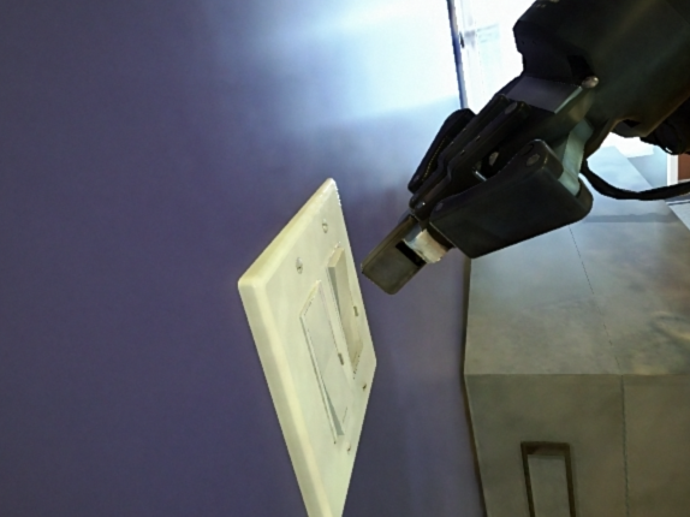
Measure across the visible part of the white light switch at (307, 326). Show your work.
Actual size ≈ 12.5 cm
Endpoints: (284, 227), (346, 494)
Apparent size = √((346 - 284)² + (494 - 227)²) = 274 px
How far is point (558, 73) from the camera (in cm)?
21.3
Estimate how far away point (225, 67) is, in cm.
18.5
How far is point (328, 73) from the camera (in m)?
0.311
